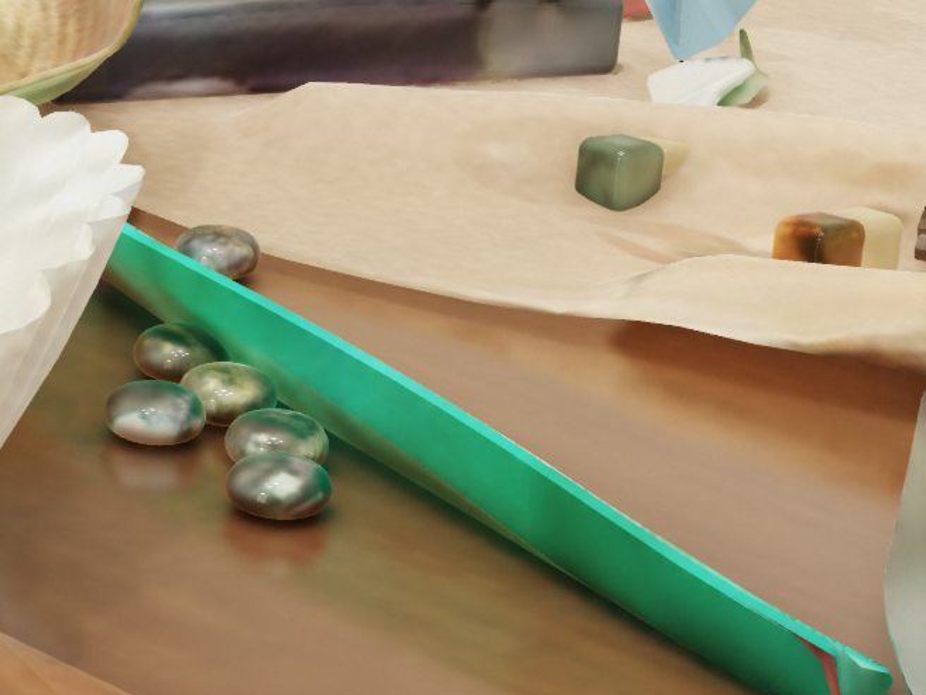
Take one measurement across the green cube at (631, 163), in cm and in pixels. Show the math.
Real span ~ 1.6 cm
Opposite edges: (625, 210), (635, 137)
Apparent span = sqrt((635 - 625)**2 + (210 - 137)**2) = 74 px
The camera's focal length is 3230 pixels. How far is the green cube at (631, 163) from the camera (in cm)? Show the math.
Distance = focal length * real span / apparent span = 3230 * 1.6 / 74 = 69.8 cm
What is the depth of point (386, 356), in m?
0.58
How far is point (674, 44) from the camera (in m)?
0.74
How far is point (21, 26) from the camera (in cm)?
65.9
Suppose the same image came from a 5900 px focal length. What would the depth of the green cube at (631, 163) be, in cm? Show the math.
Distance = focal length * real span / apparent span = 5900 * 1.6 / 74 = 127.6 cm
